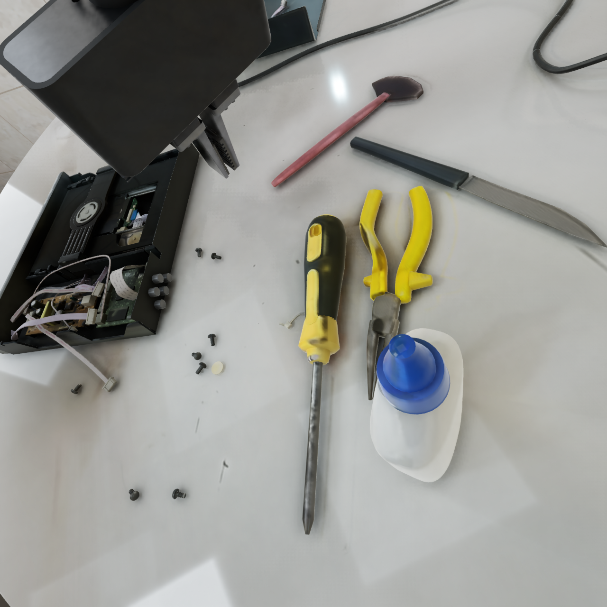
How far does the camera sit from point <299, 283>, in inches?

11.6 inches

Of the two, the black handled knife at pixel <430, 170> and the black power cord at pixel <426, 8>, which one is farther back?

the black power cord

How far does the yellow handled pliers at pixel <386, 318> lie from the point of view of this shot, in inches?

9.5 inches

